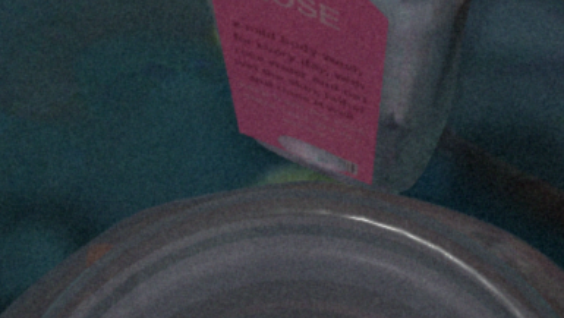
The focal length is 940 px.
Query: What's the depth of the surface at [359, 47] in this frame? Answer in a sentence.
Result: The range from the camera to the surface at [359, 47] is 10.2 inches.
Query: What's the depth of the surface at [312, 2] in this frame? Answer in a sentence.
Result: The range from the camera to the surface at [312, 2] is 9.8 inches.
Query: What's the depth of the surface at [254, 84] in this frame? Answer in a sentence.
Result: The range from the camera to the surface at [254, 84] is 12.5 inches.
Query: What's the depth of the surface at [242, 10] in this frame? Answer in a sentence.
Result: The range from the camera to the surface at [242, 10] is 10.7 inches.
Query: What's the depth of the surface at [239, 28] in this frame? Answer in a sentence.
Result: The range from the camera to the surface at [239, 28] is 11.2 inches.
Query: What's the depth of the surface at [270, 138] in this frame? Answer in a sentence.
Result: The range from the camera to the surface at [270, 138] is 14.1 inches.
